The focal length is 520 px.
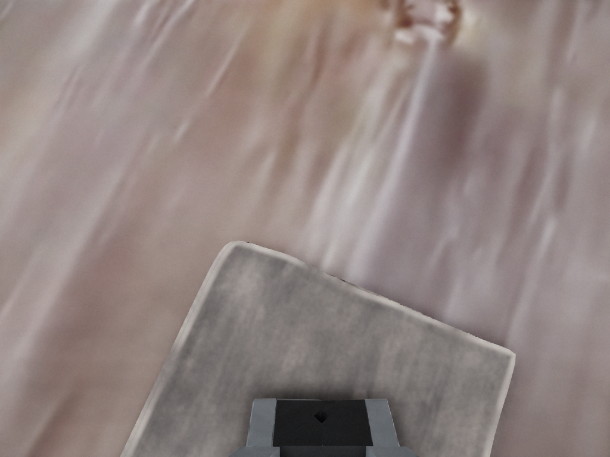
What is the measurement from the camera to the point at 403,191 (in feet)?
0.450

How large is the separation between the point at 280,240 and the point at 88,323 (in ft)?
0.168

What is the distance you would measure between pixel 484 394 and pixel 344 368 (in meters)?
0.033

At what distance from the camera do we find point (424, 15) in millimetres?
151

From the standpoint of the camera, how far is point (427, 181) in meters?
0.138

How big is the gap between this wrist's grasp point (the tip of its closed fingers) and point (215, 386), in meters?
0.026

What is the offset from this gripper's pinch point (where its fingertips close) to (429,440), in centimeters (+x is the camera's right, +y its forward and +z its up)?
(2.5, 0.2, -0.5)

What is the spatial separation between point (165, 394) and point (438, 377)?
0.065 metres

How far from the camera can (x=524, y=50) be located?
148 millimetres

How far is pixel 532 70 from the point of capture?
0.147 metres

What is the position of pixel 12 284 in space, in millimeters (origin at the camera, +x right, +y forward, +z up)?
(-73, 130, -14)

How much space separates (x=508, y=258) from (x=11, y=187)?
130 millimetres

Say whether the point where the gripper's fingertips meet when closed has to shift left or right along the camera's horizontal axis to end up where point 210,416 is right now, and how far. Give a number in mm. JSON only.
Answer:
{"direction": "left", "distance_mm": 25}

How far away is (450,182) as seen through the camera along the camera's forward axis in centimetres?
13.8

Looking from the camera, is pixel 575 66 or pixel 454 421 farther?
pixel 575 66

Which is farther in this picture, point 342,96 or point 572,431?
point 342,96

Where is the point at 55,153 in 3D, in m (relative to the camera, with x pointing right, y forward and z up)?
(-0.066, 0.139, 0.020)

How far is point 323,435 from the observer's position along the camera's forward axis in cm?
10.1

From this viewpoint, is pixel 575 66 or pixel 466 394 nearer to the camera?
pixel 466 394

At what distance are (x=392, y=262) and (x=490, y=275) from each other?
0.082 ft

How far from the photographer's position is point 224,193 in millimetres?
137

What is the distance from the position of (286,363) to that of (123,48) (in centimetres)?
9.8

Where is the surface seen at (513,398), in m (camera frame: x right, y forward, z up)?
(0.050, 0.125, -0.041)

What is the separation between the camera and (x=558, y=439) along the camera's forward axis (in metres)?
0.123
